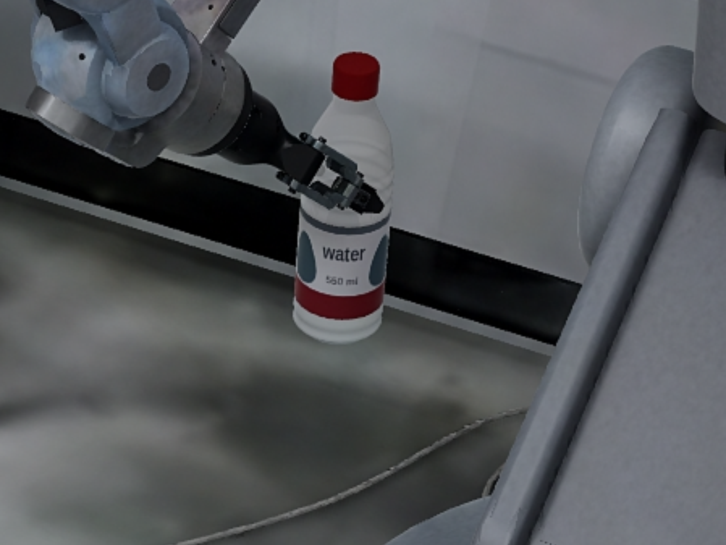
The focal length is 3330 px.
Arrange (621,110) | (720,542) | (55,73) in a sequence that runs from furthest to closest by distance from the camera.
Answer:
(55,73) > (621,110) > (720,542)

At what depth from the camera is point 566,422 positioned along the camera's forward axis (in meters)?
1.802

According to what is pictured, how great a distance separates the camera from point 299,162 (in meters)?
2.214

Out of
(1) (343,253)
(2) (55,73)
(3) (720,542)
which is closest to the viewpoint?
(3) (720,542)

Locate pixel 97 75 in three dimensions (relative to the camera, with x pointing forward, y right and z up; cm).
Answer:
(204.5, -16.3, 12.1)

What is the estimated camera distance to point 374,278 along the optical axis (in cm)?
235.0

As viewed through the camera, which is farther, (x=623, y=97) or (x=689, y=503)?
(x=623, y=97)

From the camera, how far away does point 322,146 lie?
7.275 feet

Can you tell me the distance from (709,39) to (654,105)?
9.3 centimetres

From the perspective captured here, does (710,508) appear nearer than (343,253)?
Yes

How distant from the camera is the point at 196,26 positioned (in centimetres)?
212.8

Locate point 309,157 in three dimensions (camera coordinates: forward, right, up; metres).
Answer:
(2.214, -0.035, 0.076)

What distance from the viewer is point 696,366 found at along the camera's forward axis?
1.812 m

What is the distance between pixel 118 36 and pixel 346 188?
0.277 m

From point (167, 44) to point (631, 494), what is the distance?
45.9 cm

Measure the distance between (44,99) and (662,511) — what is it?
518mm

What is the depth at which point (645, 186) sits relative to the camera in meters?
1.858

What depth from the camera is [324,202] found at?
2.240 m

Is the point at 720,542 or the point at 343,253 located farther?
the point at 343,253

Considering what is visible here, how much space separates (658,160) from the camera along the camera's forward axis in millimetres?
1865

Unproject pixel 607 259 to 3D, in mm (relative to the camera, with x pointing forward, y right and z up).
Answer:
(1839, 135, 7)

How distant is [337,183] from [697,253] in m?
0.464

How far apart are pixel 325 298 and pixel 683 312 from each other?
559 millimetres
